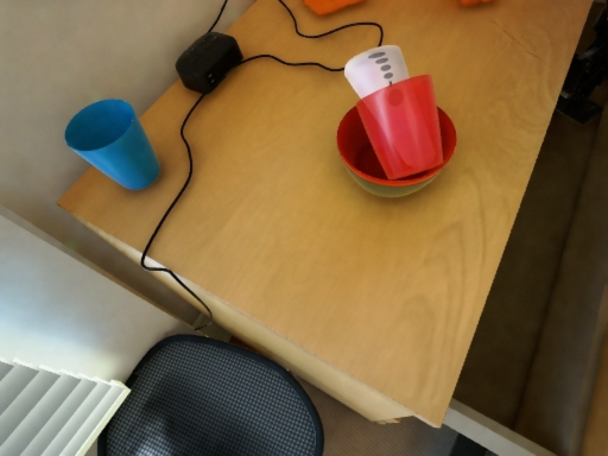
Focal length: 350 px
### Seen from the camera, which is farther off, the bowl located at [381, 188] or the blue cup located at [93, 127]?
the blue cup

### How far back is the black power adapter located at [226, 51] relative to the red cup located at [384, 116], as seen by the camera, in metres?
0.175 meters

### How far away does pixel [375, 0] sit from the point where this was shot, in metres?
0.571 meters

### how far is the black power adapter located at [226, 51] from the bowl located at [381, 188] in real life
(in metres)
0.322 meters

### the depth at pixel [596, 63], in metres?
0.563 meters

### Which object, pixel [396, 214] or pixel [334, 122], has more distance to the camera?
pixel [334, 122]

